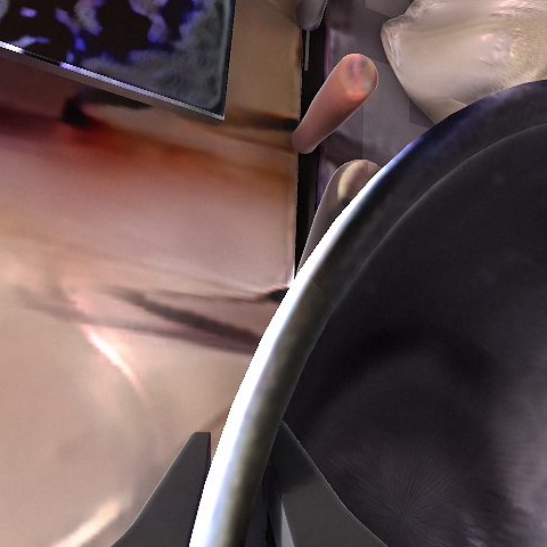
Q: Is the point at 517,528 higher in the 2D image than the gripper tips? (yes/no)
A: No.
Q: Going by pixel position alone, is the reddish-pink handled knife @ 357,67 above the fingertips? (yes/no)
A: Yes.
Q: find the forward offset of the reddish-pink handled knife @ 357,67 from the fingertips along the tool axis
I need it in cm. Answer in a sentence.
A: For the fingertips to be even with the reddish-pink handled knife @ 357,67, the arm must advance 18.6 centimeters.
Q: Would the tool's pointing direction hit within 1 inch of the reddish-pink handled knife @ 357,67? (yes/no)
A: No.
